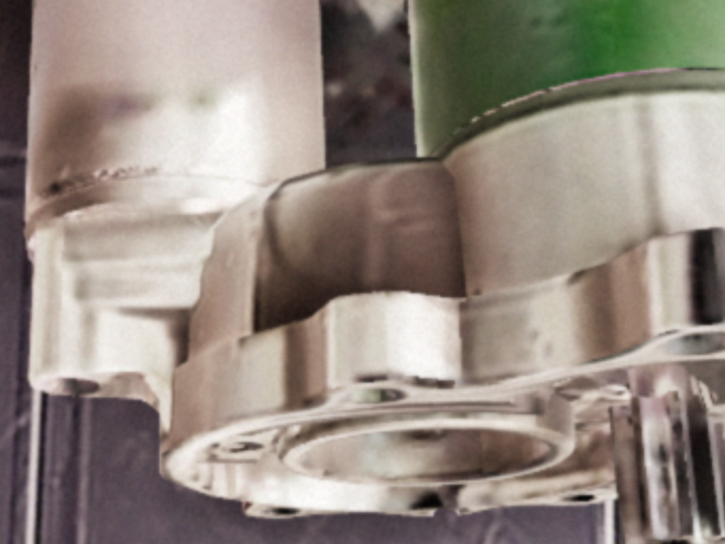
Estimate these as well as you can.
In this image, the depth of the surface at column 696, row 383 is roughly 19.2 cm.
When the surface at column 507, row 338 and the surface at column 124, row 262 are compared by camera distance, the farther is the surface at column 124, row 262.
From the lens, the surface at column 632, row 536 is about 18.9 cm away.
